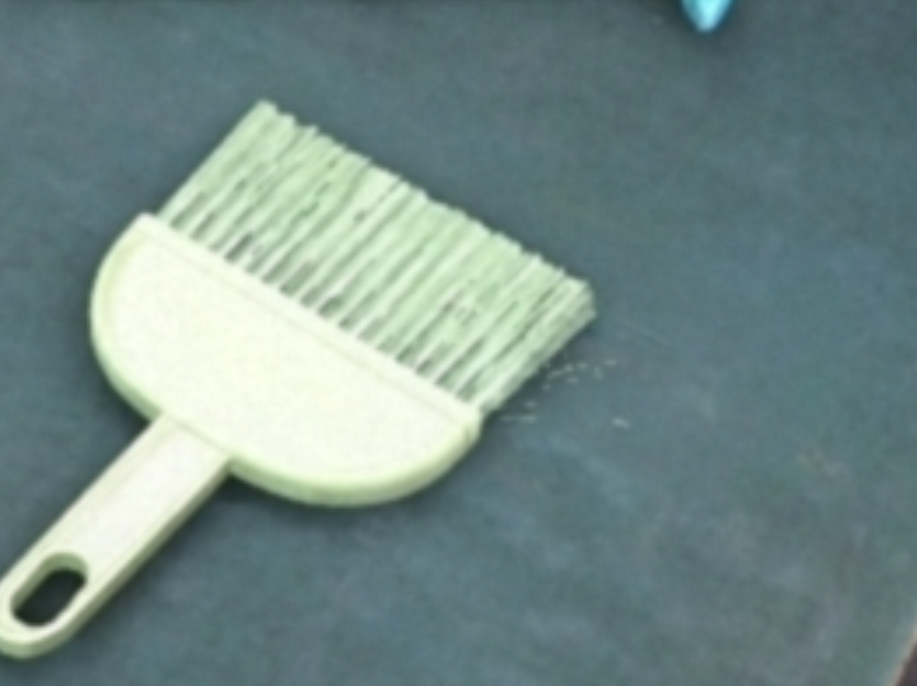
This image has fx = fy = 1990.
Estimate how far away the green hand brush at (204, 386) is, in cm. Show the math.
Actual span ≈ 9.5 cm
Edges: (94, 284), (335, 507)
Apparent span = sqrt((335 - 94)^2 + (507 - 284)^2) = 328 px
Distance = focal length * actual span / apparent span = 1990 * 9.5 / 328 = 57.6 cm
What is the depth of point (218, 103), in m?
0.633
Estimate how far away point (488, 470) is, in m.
0.563
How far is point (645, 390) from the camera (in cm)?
58.5
